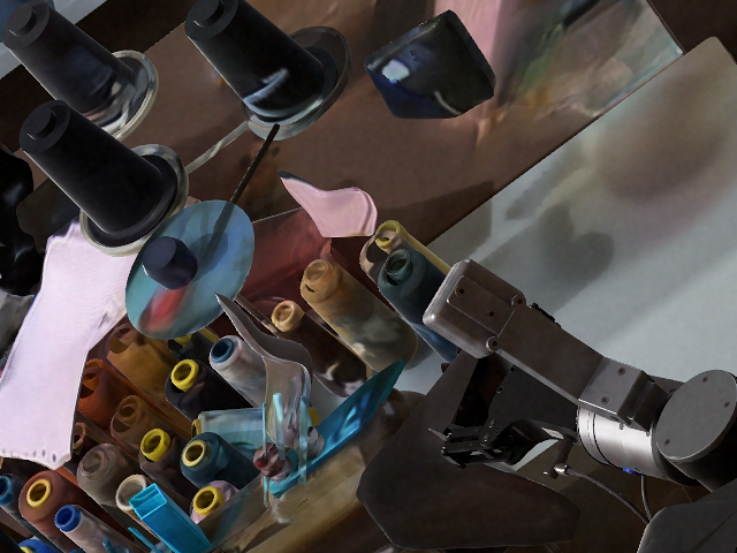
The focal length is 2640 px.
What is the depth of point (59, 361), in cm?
216.5
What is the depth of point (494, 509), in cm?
178.4
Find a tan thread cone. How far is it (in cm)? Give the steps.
Location: (347, 297)
Edge pixels: (338, 334), (376, 296)
Span in pixels = sqrt((376 - 338)**2 + (334 - 296)**2) = 54 px
Physical span ~ 4.3 cm
Distance from the camera = focal length * physical span / span in pixels = 2640 * 4.3 / 54 = 210.2 cm
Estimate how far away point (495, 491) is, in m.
1.776
